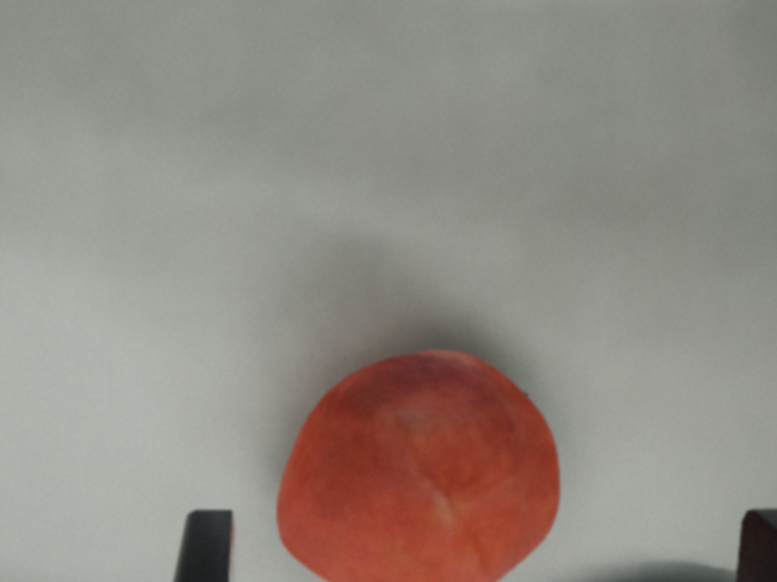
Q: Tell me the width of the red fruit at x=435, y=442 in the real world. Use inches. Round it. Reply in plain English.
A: The true width of the red fruit at x=435, y=442 is 2 in.
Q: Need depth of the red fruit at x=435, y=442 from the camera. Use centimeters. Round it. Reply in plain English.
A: From the lens, the red fruit at x=435, y=442 is about 17 cm away.
